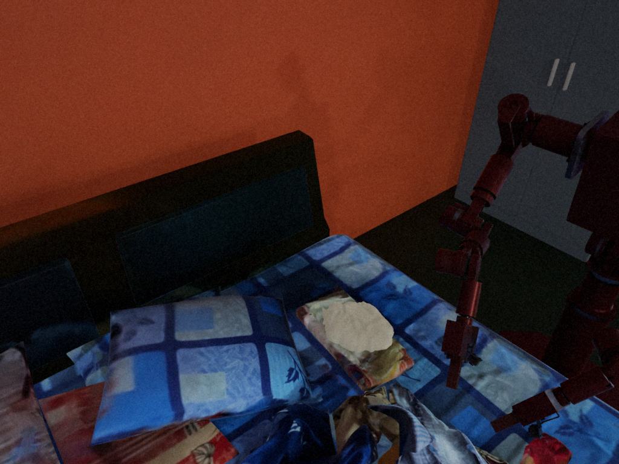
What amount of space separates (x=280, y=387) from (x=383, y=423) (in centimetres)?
28.6

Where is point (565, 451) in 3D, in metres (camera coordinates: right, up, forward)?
(0.609, -0.522, 1.114)

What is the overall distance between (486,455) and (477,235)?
21.74 inches

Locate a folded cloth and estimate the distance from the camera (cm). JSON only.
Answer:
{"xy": [358, 373], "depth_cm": 129.5}

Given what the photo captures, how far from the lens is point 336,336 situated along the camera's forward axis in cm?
135.2

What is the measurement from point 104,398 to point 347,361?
0.631 meters

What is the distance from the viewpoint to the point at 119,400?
108.0cm

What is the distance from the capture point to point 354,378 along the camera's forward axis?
51.06 inches

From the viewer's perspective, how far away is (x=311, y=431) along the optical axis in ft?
3.849

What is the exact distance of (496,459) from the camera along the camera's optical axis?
3.731 ft

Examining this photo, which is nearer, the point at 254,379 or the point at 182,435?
the point at 182,435

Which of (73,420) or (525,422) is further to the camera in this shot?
(73,420)

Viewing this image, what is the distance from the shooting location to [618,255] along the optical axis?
4.363 ft

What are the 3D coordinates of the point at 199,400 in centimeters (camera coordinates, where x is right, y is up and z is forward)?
(-27.2, -41.7, 115.4)

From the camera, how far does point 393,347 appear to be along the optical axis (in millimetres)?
1347

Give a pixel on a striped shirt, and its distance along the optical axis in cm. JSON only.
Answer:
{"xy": [423, 446], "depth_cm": 102.4}

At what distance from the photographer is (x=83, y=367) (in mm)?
1294

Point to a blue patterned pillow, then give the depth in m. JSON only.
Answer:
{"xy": [227, 377], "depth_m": 1.213}

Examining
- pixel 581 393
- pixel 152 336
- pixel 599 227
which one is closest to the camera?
pixel 581 393

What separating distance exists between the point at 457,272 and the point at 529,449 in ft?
1.456
